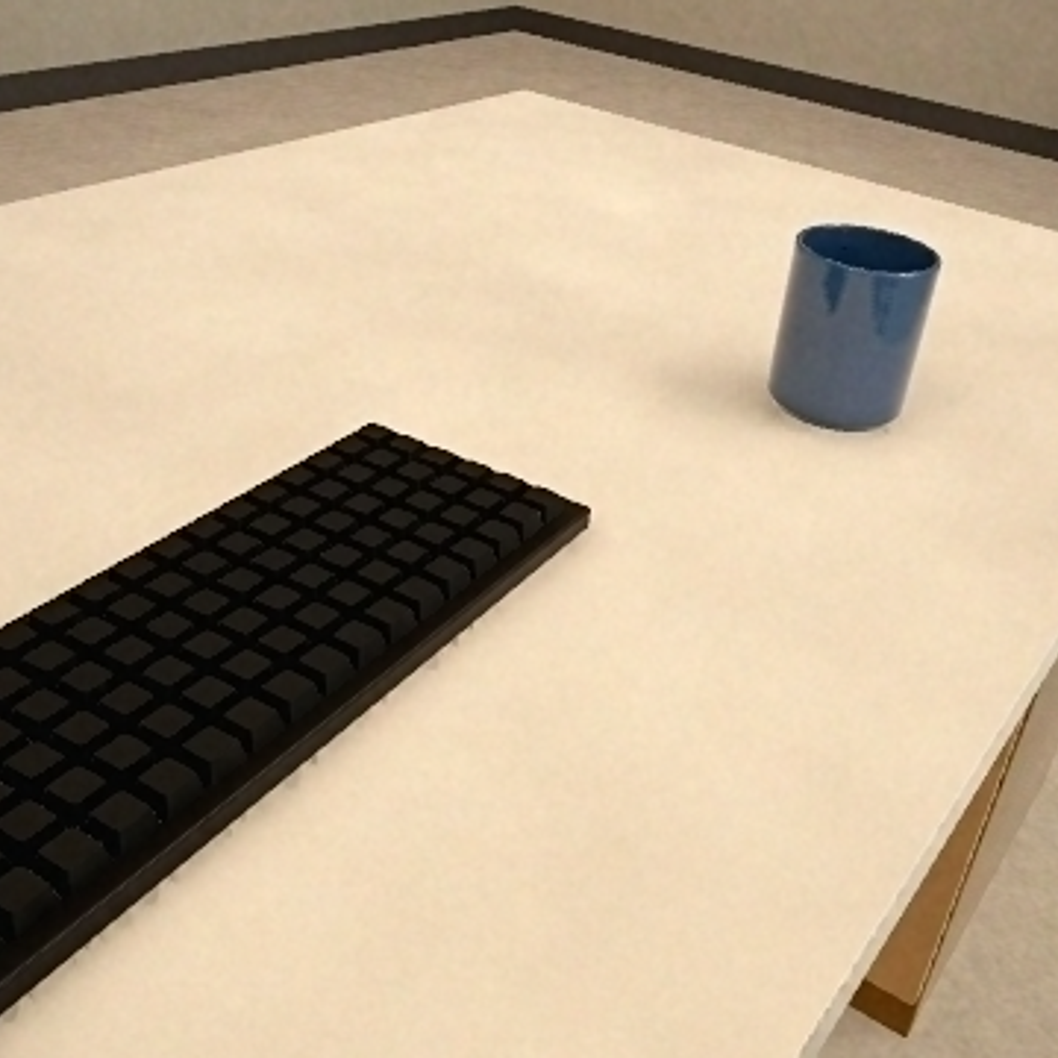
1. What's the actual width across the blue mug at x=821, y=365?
77 millimeters or so.
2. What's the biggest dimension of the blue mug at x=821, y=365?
It's about 122 millimeters long.
